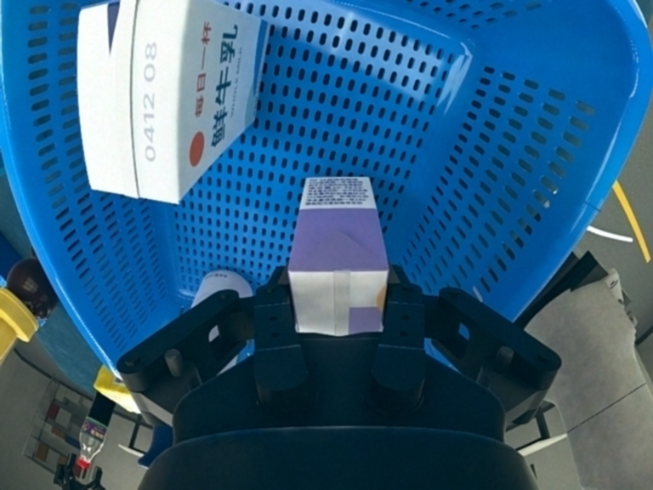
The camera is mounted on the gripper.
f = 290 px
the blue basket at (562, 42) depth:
2.7 inches.
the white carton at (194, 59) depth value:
2.4 inches.
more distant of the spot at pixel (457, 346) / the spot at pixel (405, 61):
The spot at pixel (405, 61).
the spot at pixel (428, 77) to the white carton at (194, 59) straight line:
5.4 inches.
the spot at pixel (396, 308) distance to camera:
3.5 inches.
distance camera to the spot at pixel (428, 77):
5.7 inches.
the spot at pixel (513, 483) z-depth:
0.8 inches.
